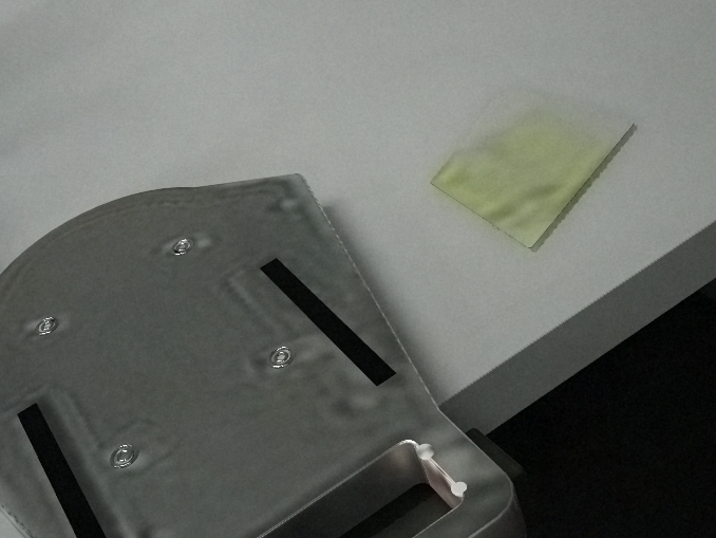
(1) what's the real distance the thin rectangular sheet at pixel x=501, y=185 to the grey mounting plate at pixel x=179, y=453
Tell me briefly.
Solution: It comes to 18.8 cm.
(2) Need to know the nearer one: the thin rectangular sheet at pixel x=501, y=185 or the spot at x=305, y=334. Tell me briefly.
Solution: The spot at x=305, y=334 is in front.
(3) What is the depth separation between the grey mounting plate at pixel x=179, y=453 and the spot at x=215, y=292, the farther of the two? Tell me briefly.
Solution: Approximately 6.5 cm.
